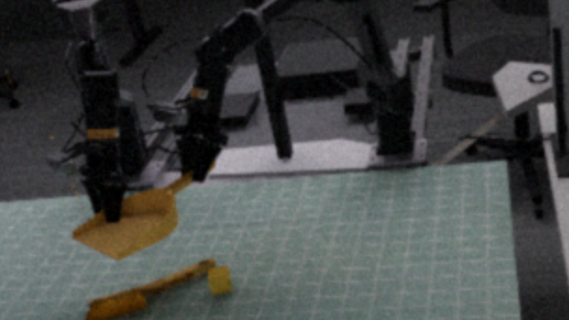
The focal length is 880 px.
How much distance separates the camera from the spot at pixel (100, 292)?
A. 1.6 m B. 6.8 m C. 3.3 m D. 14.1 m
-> A. 1.6 m
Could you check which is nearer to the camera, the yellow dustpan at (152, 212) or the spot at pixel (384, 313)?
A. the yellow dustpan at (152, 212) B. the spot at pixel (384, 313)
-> B. the spot at pixel (384, 313)
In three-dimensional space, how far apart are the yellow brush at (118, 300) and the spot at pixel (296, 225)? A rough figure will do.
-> 0.4 m
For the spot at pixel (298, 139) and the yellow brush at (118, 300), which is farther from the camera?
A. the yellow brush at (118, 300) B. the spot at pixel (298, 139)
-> B. the spot at pixel (298, 139)
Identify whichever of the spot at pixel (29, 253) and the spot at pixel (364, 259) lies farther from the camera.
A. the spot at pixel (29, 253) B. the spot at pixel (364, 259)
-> A. the spot at pixel (29, 253)
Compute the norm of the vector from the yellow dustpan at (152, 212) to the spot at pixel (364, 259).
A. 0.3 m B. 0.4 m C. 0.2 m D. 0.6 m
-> B. 0.4 m
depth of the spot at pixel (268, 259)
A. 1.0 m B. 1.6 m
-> B. 1.6 m
